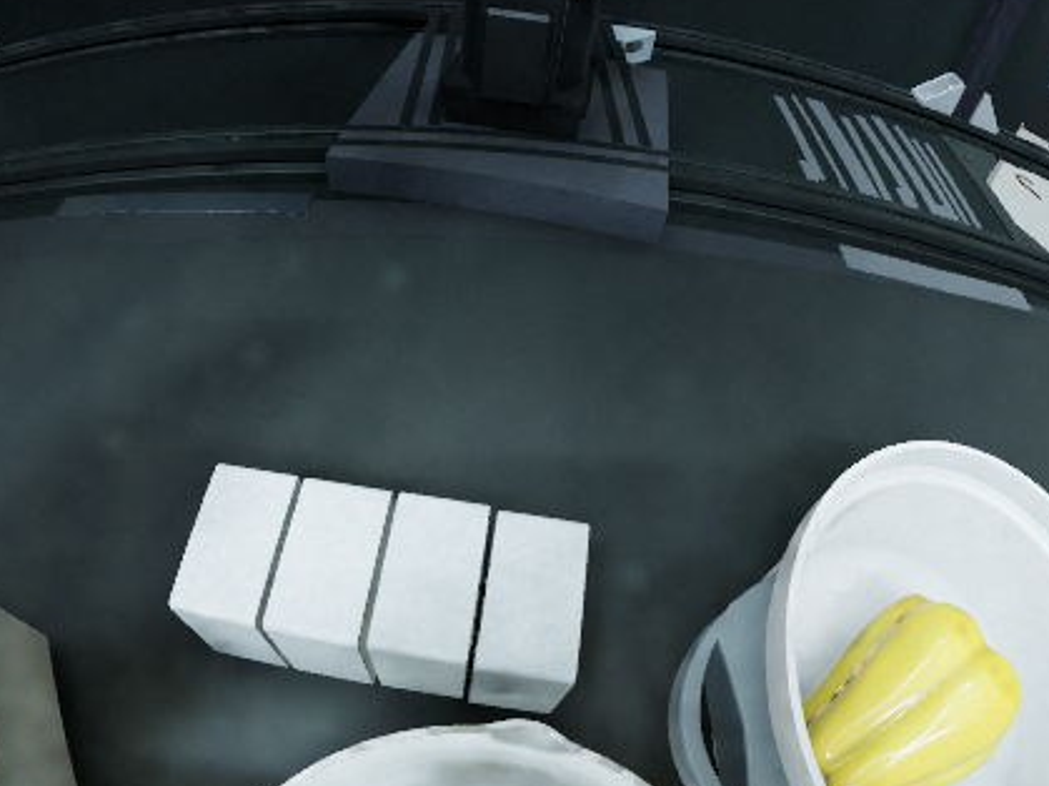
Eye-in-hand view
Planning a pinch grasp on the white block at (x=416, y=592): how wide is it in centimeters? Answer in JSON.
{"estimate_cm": 2.1}
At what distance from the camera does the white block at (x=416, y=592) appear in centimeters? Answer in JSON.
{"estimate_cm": 14.0}
